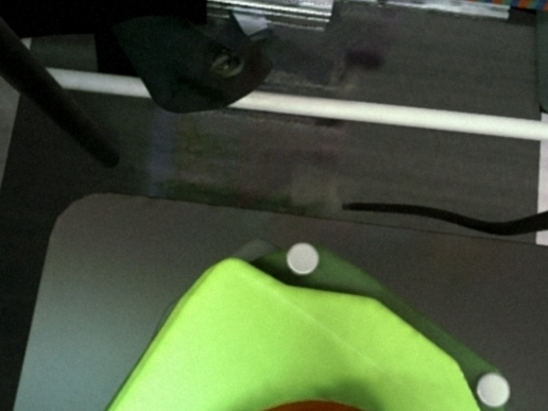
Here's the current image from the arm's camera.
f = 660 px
- what is distance between the surface at (195, 38) and the surface at (364, 71)
- ~12.1 in
- What distance separates the surface at (271, 208) from the camera?
- ~43.9 in
- At what distance from the camera does the surface at (426, 90) appear?
- ~45.5 in
- Figure out whether the surface at (32, 278) or the surface at (47, 82) is nearer the camera.
- The surface at (47, 82)
- Let me know the depth of the surface at (242, 216).
- ~10.3 in
- Guess how far the surface at (195, 38) is from the lens.
- ~41.6 in
